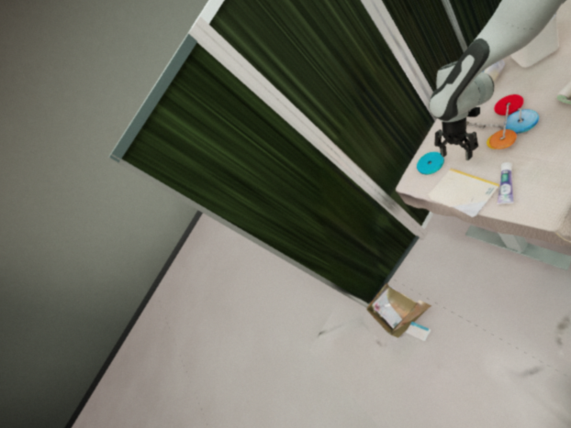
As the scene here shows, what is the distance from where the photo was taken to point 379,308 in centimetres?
195.5

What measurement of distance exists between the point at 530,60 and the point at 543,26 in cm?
74.7

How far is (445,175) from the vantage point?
1293 millimetres

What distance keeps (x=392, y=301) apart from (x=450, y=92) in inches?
57.44

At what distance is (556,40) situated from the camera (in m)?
1.172

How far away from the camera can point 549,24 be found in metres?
1.117

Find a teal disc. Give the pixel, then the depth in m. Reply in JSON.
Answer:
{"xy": [435, 167], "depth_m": 1.338}

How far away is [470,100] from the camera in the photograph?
87.6cm

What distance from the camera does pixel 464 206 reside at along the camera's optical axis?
1182 mm

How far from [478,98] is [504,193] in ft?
1.357

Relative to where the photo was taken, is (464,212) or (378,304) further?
(378,304)

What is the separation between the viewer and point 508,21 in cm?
66.5

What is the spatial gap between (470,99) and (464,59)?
0.146 m

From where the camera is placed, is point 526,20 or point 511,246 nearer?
point 526,20

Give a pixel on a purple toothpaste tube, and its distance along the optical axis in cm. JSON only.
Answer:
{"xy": [506, 187], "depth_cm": 109.2}

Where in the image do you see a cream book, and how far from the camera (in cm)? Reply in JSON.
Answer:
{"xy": [464, 187], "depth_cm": 121.2}

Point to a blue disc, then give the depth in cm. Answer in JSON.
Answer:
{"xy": [524, 126], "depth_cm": 115.1}

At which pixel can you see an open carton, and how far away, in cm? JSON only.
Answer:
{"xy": [403, 301], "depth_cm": 190.2}

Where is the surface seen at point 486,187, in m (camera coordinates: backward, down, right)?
(-1.155, -0.101, 0.791)

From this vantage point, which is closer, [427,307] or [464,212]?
[464,212]

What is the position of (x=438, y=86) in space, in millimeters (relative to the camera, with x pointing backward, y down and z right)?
(-986, -417, 516)

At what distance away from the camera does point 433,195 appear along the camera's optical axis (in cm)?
129.0

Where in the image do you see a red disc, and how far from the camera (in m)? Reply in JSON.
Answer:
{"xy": [513, 107], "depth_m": 1.210}
